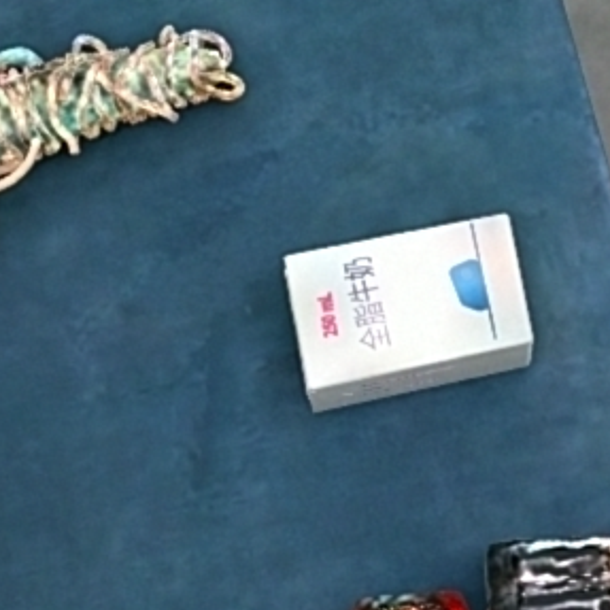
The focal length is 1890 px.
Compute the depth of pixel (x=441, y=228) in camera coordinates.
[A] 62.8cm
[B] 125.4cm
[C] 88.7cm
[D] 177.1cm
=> C
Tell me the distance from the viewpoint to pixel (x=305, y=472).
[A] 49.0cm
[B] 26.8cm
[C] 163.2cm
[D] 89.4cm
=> D
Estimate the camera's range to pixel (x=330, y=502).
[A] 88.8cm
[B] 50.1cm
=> A
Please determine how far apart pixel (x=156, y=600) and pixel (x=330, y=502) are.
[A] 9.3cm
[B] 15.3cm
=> A
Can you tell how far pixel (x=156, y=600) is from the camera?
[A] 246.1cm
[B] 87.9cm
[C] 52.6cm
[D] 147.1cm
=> B
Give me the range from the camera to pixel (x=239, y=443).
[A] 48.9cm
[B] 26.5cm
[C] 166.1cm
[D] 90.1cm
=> D
